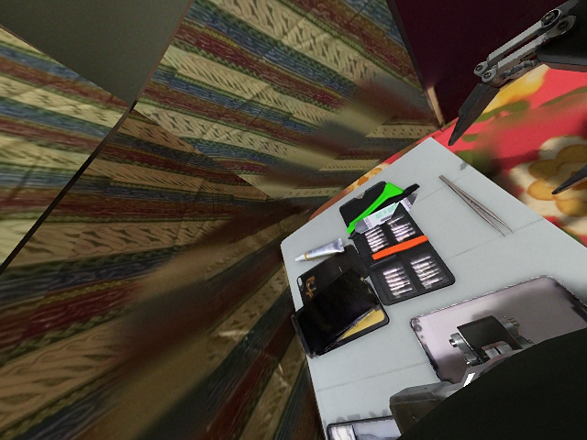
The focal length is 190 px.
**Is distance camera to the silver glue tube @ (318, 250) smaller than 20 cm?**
no

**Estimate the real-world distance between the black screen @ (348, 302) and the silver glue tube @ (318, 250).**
approximately 10.8 cm

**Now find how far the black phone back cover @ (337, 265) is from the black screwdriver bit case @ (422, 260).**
approximately 13.5 cm

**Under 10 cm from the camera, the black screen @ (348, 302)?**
no

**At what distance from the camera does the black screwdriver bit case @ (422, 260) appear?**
approximately 26.8 cm

